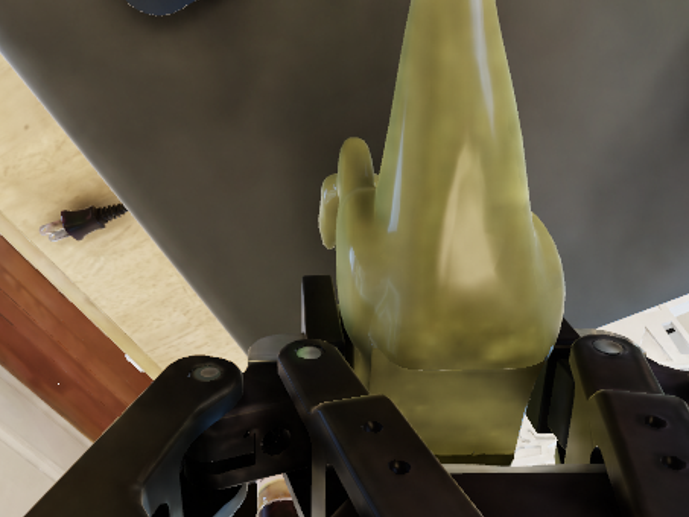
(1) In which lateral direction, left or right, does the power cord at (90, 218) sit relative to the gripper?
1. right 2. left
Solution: 2
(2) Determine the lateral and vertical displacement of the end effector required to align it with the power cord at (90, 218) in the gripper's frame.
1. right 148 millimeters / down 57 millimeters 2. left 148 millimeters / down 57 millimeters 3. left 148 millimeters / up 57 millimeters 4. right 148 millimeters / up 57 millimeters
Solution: 2
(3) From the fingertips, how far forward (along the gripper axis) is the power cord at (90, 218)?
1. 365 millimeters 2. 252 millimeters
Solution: 2
